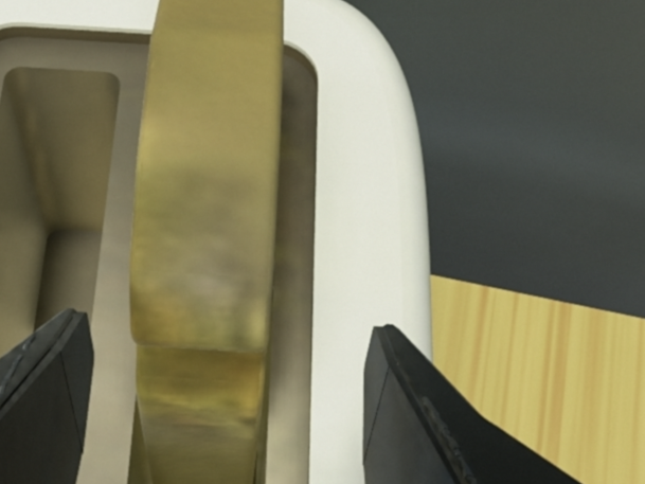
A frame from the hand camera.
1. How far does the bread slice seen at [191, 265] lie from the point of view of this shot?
Approximately 0.190 meters.
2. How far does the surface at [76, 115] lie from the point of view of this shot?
Approximately 0.287 meters.
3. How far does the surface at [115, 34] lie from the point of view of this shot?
Approximately 0.272 meters.
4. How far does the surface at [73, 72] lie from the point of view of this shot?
Approximately 0.271 meters.
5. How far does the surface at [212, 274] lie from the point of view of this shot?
Approximately 0.190 meters.
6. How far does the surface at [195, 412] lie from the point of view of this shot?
Approximately 0.220 meters.
